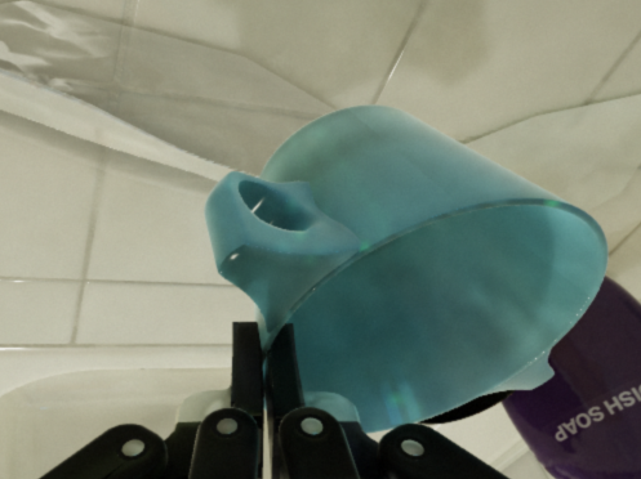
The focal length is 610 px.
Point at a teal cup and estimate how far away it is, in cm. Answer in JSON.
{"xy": [415, 323], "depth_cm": 21.2}
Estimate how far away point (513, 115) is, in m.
0.290
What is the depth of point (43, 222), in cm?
27.8
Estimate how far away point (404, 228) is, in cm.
12.7
